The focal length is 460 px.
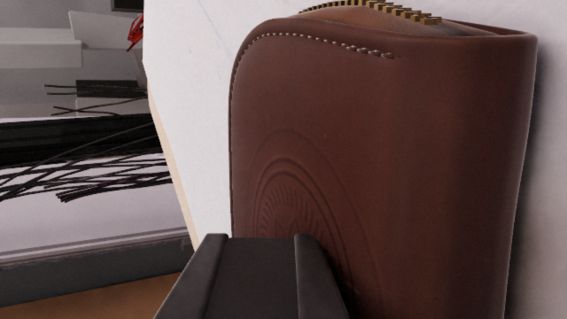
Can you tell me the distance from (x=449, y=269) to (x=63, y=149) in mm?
1218

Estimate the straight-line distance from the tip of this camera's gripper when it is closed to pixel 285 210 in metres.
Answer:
0.018

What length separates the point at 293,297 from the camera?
73 mm

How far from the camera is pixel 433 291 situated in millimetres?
72

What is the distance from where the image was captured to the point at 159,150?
4.112 feet

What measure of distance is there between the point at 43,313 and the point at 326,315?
1862mm

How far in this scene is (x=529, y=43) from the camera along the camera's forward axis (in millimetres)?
67

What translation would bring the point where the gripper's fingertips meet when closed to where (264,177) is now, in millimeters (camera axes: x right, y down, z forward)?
(0, -23, 17)

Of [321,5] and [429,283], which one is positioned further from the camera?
[321,5]

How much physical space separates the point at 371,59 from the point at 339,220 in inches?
1.15

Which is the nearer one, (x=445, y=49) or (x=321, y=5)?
(x=445, y=49)

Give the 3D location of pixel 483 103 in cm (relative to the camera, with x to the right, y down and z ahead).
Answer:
(2.8, -0.8, 6.6)

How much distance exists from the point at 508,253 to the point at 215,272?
4.9cm

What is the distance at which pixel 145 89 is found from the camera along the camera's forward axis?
124.2 centimetres

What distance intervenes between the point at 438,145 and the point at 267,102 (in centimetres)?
4.9

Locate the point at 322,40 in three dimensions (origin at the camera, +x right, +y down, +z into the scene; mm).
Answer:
(7, -22, 86)

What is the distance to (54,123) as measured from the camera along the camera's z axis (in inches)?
45.65

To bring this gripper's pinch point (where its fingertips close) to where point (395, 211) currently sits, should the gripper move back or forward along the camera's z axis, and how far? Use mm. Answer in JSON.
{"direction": "back", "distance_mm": 23}

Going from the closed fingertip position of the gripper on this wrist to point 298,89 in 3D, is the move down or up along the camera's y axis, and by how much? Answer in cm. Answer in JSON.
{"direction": "up", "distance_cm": 4.1}

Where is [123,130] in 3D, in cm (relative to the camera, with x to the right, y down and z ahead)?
(-41.5, -7.5, 120.5)

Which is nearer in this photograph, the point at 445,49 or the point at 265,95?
the point at 445,49

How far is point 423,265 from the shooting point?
2.83 inches

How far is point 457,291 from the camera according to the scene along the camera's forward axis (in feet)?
0.238

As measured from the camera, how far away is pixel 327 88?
0.278ft

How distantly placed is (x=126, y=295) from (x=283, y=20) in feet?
6.046
